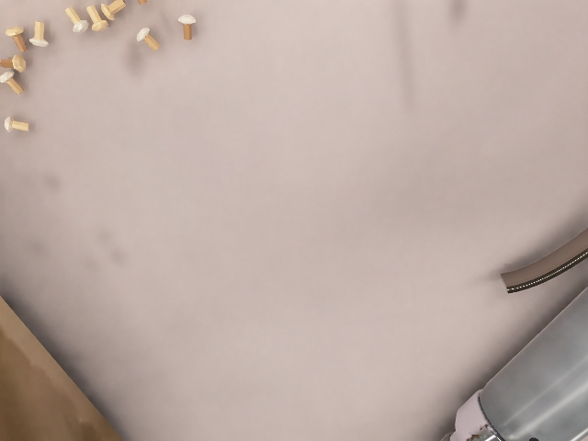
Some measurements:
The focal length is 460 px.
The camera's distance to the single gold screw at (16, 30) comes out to 115mm.
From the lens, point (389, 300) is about 162mm away.
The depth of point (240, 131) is 133mm.
